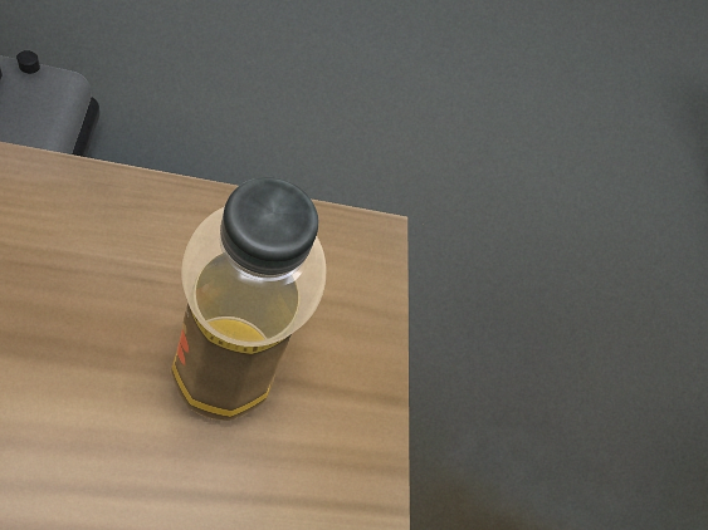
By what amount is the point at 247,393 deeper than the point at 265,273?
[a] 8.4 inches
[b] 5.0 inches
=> b
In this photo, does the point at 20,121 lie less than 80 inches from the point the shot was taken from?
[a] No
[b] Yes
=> b
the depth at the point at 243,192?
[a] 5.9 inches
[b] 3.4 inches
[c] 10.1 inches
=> c
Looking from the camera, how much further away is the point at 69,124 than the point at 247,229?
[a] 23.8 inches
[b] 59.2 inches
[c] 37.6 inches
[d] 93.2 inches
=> c
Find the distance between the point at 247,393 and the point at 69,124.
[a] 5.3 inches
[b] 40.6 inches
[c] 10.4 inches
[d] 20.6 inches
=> b
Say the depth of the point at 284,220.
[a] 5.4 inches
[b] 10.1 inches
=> b
